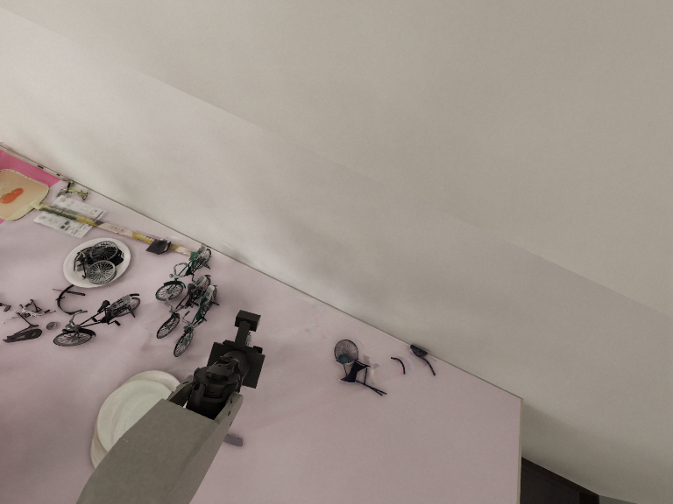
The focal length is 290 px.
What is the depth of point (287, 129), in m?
0.409
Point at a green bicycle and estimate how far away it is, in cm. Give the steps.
Pixel: (203, 300)
Opposite edges: (176, 344), (217, 289)
Size in the image = sqrt((217 - 176)**2 + (344 - 289)**2) = 69 px
Physical size ~ 16.4 cm
Depth = focal length * physical size / size in the image = 290 * 16.4 / 69 = 68.9 cm
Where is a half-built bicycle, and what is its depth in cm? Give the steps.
Pixel: (343, 359)
Opposite edges: (340, 380), (367, 364)
Size in the image = sqrt((367 - 340)**2 + (380 - 364)**2) = 31 px
Physical size ~ 8.3 cm
Depth = focal length * physical size / size in the image = 290 * 8.3 / 31 = 77.6 cm
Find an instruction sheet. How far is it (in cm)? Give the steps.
Pixel: (46, 218)
Opposite edges: (38, 215), (86, 231)
Size in the image = sqrt((86 - 38)**2 + (231 - 215)**2) = 51 px
Physical size ~ 13.7 cm
Depth = focal length * physical size / size in the image = 290 * 13.7 / 51 = 77.9 cm
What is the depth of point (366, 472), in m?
0.655
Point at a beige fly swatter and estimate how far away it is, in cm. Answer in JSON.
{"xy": [26, 193], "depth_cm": 82.2}
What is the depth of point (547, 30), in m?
0.231
